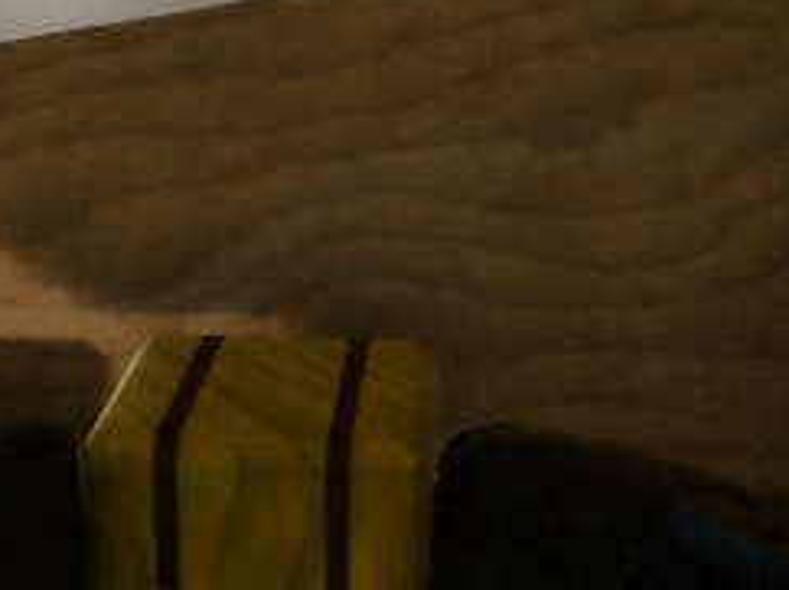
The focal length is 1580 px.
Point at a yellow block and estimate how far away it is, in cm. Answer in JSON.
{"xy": [321, 506], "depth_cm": 12.7}
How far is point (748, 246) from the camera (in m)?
0.177
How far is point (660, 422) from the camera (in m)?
0.185
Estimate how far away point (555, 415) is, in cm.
18.6
